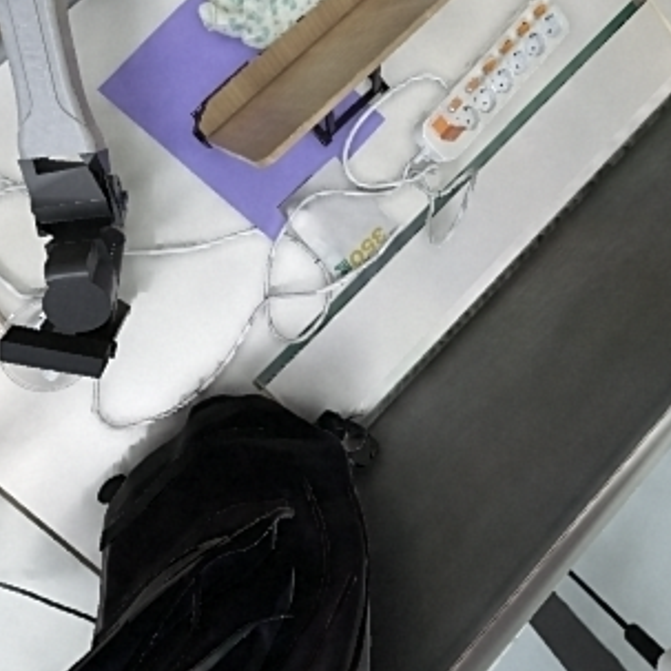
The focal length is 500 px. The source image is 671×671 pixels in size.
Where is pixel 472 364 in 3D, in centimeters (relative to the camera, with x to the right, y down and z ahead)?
(19.4, 2.6, 72.4)

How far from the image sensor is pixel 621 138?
0.817m

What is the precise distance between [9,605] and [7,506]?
13.9 centimetres

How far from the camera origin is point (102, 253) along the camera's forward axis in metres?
0.462

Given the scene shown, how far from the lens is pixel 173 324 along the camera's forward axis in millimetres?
725

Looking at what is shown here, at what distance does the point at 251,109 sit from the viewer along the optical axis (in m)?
0.613

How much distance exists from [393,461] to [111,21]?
71.9cm

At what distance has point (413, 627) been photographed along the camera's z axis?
49.2cm

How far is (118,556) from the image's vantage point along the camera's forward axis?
25.09 inches

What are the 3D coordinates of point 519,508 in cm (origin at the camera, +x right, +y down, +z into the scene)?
(16.7, 14.6, 49.0)

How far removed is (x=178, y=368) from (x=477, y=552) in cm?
45.9

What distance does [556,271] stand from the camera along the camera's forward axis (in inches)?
28.68

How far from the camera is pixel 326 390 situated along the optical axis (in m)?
0.794
